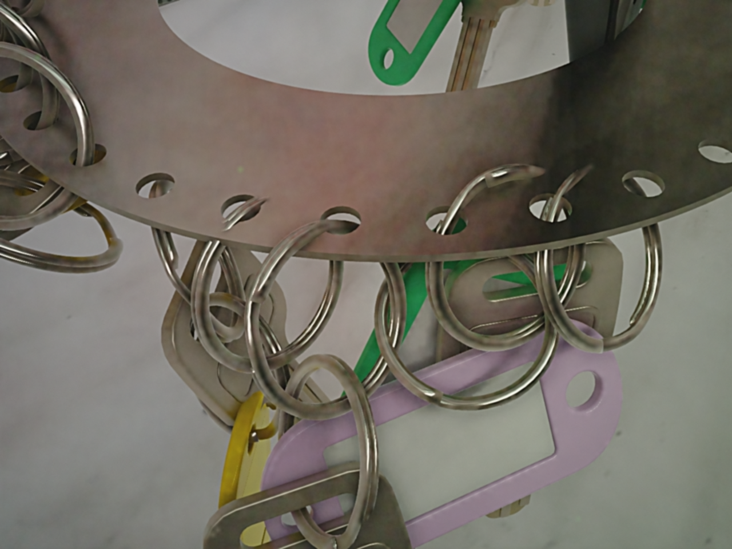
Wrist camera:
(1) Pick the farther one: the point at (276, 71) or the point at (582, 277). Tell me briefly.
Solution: My answer is the point at (276, 71).
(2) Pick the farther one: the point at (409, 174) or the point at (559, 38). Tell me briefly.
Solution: My answer is the point at (559, 38).
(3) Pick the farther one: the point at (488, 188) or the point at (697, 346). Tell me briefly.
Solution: My answer is the point at (697, 346).
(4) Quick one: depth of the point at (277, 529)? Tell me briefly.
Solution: That's 7.6 cm.
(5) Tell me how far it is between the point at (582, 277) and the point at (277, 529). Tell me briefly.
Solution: They're about 4.8 cm apart.
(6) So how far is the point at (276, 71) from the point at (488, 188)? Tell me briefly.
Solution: 35.9 cm or so.
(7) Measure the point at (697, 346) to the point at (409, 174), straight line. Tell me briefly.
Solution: roughly 23.1 cm
